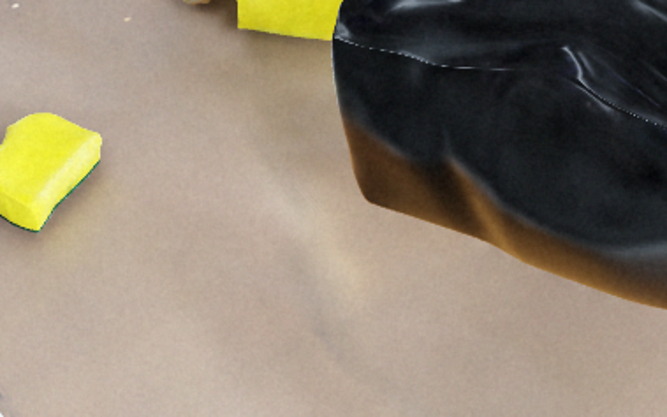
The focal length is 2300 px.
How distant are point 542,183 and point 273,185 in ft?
1.01

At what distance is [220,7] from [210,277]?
237 millimetres

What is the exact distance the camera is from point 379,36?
3.599 feet

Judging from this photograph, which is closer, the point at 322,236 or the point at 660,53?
the point at 660,53

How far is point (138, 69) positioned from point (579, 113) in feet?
1.41

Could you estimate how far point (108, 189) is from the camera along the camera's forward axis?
1.32m

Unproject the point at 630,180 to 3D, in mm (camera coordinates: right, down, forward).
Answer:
(132, -12, 1018)

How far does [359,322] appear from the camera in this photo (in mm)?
1229

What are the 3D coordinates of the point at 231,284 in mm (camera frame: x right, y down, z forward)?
(-56, 41, 1257)

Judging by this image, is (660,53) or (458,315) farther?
(458,315)

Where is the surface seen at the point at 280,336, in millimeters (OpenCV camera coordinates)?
(-28, 68, 1226)

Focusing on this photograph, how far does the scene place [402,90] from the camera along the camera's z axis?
107.6 cm

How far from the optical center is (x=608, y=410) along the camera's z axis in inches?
46.18

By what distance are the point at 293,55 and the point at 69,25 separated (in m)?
0.14

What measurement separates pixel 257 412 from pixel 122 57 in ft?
1.01

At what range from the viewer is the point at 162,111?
4.480 ft

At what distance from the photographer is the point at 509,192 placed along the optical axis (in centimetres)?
103.9

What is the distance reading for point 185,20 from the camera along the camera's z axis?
1.43m

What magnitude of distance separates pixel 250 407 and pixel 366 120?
0.606 feet

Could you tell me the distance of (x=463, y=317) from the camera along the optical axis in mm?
1227
